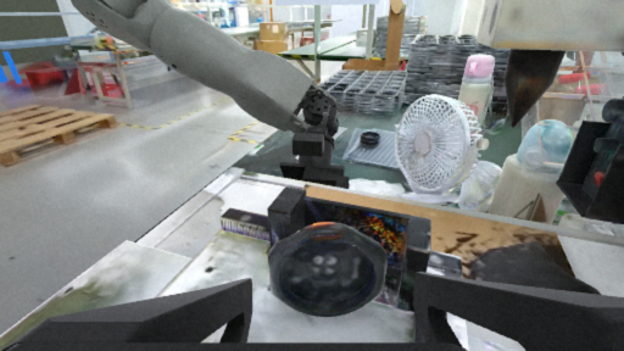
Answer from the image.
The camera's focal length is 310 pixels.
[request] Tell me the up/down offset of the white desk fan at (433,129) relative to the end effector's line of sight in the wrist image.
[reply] up: 0.06 meters
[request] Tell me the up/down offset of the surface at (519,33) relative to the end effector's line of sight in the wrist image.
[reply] up: 0.11 meters
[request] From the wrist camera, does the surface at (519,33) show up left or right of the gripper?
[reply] right
